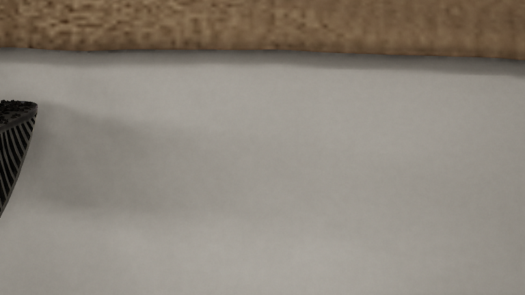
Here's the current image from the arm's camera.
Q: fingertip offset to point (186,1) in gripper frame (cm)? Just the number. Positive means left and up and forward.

-5.1, 1.3, 1.6

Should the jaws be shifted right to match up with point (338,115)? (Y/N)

Y

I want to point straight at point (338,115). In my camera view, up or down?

down

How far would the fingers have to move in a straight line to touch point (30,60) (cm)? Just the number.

1.4

